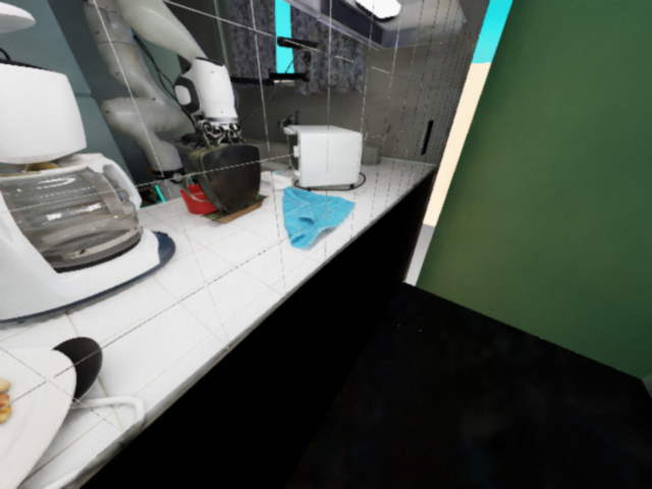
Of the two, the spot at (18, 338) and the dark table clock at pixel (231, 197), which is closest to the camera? The spot at (18, 338).
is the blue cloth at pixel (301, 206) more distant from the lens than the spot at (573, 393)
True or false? False.
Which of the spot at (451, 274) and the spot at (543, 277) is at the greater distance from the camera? The spot at (451, 274).
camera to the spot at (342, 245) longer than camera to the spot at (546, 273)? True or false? False.
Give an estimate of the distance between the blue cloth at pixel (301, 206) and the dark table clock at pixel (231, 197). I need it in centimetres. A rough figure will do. 20 cm.
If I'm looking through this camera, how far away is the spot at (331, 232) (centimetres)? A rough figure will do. 55 cm.
